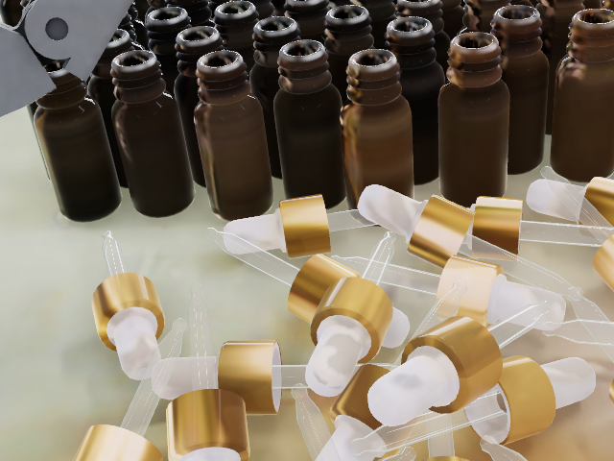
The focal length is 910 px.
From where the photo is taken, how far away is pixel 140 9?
399mm

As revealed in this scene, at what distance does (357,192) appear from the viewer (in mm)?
307

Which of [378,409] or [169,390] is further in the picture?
[169,390]

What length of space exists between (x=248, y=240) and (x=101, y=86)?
85mm

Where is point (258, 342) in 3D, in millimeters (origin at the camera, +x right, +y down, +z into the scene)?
(-13, 30, 242)

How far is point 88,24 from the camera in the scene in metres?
0.242

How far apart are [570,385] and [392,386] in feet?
0.188

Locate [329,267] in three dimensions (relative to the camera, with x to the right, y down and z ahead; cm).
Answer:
(0.7, 1.1, 26.3)

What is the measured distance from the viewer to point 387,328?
24.5 centimetres

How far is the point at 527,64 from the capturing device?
309 millimetres

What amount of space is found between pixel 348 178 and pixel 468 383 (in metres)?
0.117

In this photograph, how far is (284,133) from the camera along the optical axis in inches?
12.15

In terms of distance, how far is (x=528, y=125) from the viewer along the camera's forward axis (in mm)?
319

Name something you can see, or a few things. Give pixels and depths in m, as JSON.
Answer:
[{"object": "gold dropper", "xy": [393, 211], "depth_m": 0.275}, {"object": "dark brown bottle", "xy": [226, 105], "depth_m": 0.301}]

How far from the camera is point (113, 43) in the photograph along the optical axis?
320mm

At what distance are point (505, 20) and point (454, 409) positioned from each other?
0.149 meters

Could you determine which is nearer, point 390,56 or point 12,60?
point 12,60
